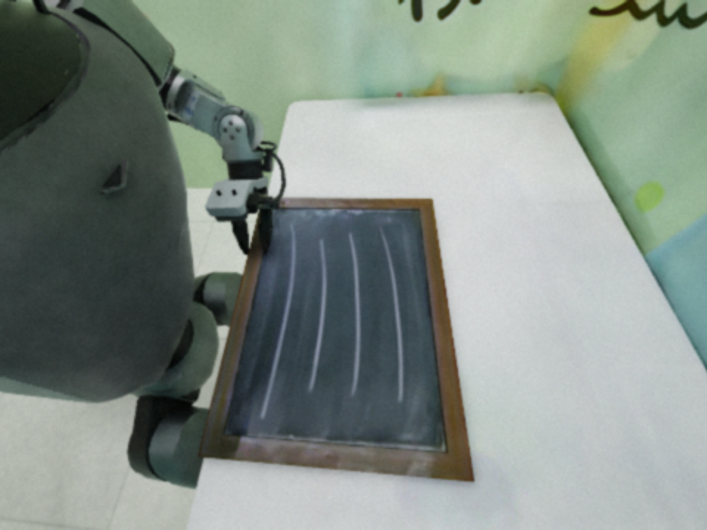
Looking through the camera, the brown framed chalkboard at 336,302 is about 17 inches away.
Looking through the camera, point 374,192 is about 22 inches away.
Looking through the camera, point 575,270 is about 19 inches away.
